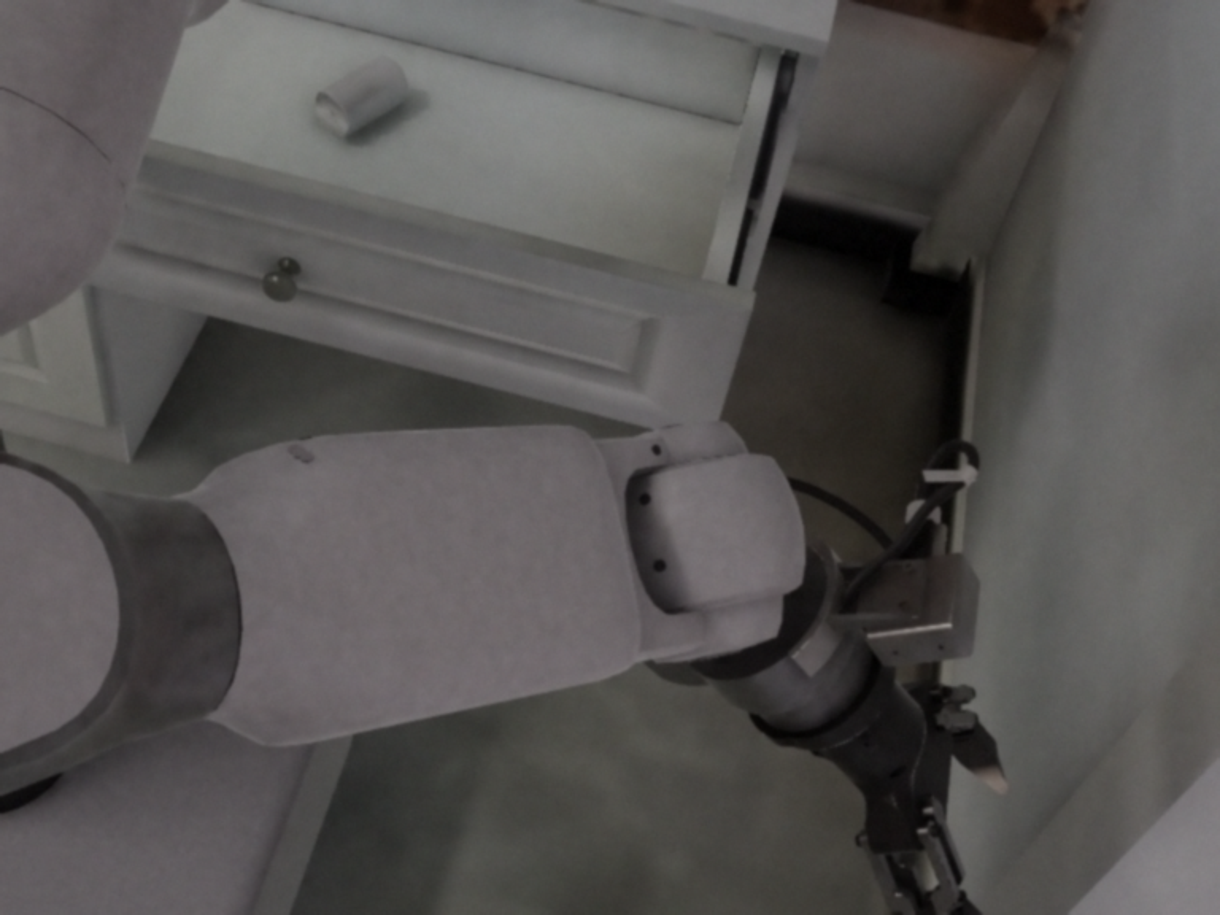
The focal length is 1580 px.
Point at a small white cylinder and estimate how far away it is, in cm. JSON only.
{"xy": [356, 96], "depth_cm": 114.4}
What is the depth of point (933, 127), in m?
1.963
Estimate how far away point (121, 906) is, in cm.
117.1
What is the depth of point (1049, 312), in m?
1.581
